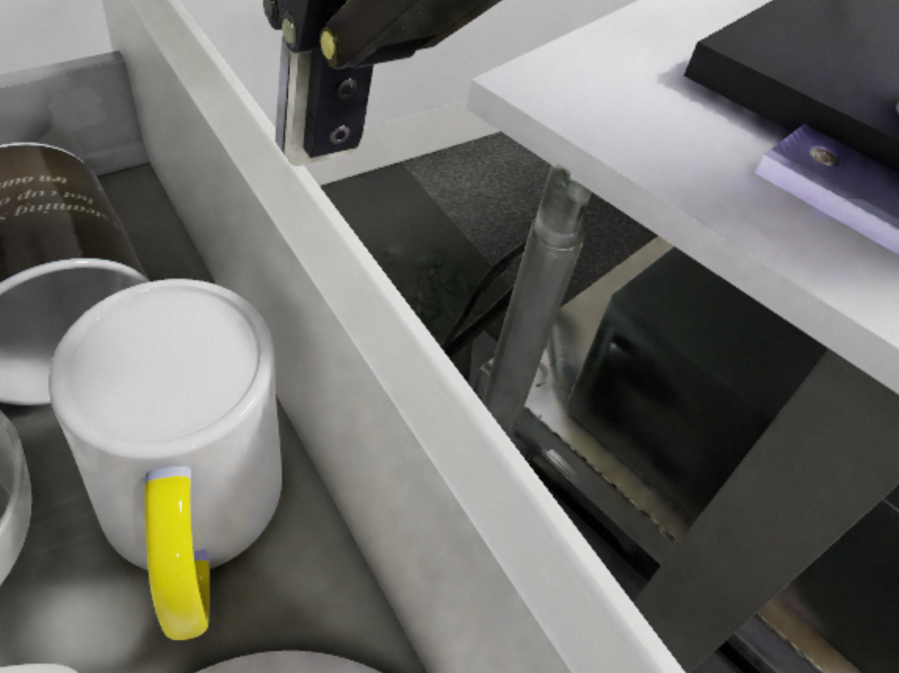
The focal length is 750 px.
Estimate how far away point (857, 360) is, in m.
0.385
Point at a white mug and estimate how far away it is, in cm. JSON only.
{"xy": [174, 460], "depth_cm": 25.2}
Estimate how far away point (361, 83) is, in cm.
19.5
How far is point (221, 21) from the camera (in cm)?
120.8
